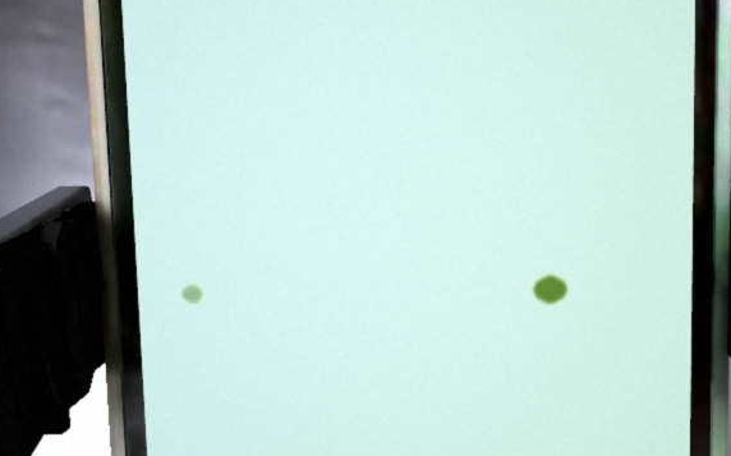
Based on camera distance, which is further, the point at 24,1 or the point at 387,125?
the point at 24,1

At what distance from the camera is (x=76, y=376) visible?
7.7 cm

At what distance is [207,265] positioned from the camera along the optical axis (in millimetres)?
83

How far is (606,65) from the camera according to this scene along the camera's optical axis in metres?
0.077

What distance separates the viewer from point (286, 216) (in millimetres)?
82

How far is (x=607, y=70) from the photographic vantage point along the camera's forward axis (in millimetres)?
77

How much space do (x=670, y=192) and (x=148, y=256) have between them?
0.062 metres

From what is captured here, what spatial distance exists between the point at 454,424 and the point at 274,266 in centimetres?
2.9

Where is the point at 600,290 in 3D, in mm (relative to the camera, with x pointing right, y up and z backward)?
(28, -7, -80)

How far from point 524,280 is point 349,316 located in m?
0.021

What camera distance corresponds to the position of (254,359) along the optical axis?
0.084 meters

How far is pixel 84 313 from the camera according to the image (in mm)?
80

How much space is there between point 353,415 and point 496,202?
0.102 feet

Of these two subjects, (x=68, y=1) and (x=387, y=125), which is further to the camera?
(x=68, y=1)

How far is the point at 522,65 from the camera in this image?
0.078 meters

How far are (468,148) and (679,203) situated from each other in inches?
1.00

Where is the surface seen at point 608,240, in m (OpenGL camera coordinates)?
(0.029, -0.002, -0.079)

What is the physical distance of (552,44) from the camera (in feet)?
0.255

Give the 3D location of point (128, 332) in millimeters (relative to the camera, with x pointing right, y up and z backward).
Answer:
(-29, -13, -85)

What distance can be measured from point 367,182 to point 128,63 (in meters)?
0.031
